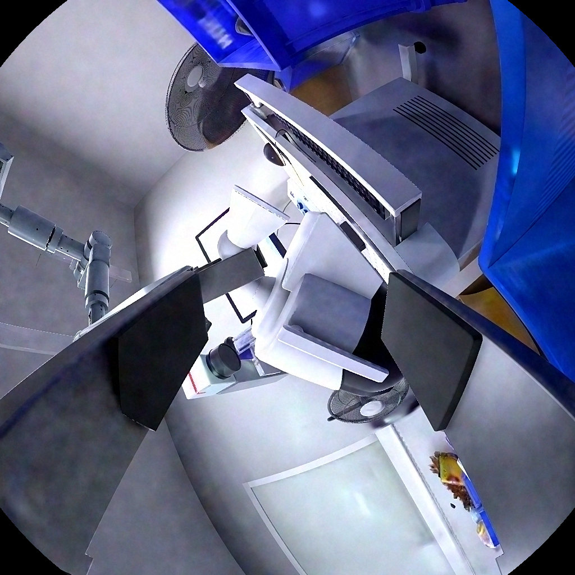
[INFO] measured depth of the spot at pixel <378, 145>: 26.8 inches
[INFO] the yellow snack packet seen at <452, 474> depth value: 34.9 inches
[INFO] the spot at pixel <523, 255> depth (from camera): 10.7 inches
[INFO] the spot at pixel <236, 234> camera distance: 8.3 inches
